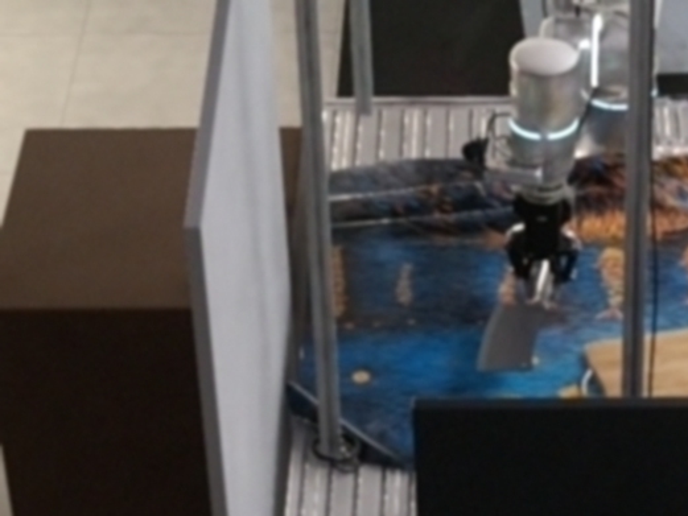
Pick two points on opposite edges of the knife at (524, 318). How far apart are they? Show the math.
Physical span ≈ 7.9 cm
Edge pixels: (493, 311), (541, 323)
Span in pixels = √((541 - 493)² + (323 - 311)²) = 49 px
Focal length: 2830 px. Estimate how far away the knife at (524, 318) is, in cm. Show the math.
Depth = focal length · physical span / span in pixels = 2830 · 7.9 / 49 = 456.3 cm
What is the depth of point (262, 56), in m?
4.107
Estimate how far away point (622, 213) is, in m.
4.688
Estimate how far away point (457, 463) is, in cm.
364.9
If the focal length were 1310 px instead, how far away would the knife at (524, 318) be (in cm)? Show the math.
Depth = focal length · physical span / span in pixels = 1310 · 7.9 / 49 = 211.2 cm
